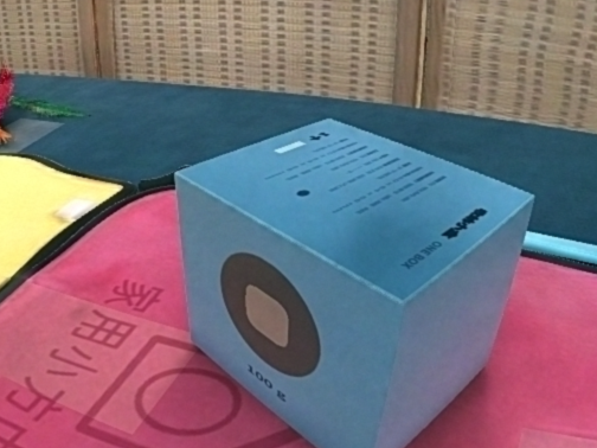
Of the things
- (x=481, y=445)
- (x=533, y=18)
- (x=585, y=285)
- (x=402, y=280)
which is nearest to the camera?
(x=402, y=280)

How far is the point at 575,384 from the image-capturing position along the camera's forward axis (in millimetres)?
183

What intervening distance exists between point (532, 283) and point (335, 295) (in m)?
0.149

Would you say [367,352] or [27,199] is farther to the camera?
[27,199]

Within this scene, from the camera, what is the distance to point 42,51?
845mm

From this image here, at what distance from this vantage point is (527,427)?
167 mm

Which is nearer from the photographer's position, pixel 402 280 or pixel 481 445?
pixel 402 280

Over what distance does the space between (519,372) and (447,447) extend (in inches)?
1.82

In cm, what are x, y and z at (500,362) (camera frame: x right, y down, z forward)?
(7.6, 5.2, 19.4)

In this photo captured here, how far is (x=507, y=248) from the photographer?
0.153m

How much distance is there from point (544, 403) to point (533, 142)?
0.888 feet

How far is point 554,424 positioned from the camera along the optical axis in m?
0.167

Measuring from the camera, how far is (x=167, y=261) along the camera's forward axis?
0.245 m

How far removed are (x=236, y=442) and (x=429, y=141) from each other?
0.284 metres

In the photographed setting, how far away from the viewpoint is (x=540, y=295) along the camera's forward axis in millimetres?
231

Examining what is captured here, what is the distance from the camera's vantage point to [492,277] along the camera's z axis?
0.153m

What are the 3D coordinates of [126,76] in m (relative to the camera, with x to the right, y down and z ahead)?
(-0.273, -0.235, 0.824)
